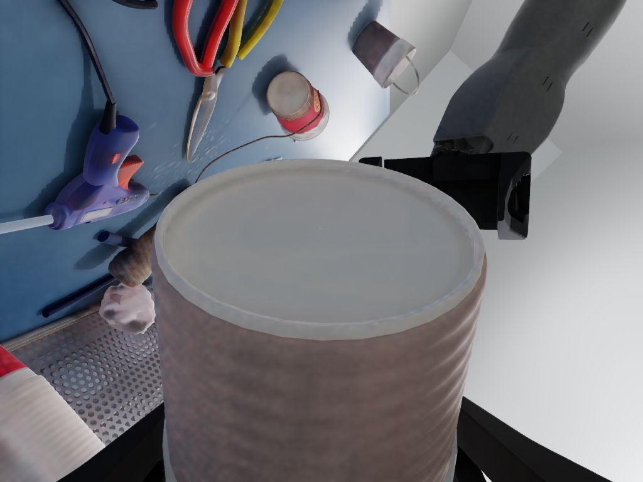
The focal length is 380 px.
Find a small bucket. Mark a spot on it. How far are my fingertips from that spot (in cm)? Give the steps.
Where the fingertips would meet: pixel (307, 409), depth ≈ 10.9 cm
Small bucket: pixel (395, 54), depth ≈ 56.3 cm
Forward = object depth - fingertip depth = 56.3 - 10.9 = 45.4 cm
Right of the fingertips ≈ 11.4 cm
Down from the fingertips ≈ -32.5 cm
Straight-line distance = sqrt(forward^2 + right^2 + down^2) = sqrt(45.4^2 + 11.4^2 + (-32.5)^2) = 57.0 cm
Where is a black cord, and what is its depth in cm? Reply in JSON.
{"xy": [102, 80], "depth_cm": 24.5}
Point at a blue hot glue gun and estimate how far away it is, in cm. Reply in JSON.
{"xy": [86, 198], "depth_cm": 30.5}
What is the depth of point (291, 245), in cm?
6.3
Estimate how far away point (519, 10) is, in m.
0.463
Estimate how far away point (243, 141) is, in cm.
53.5
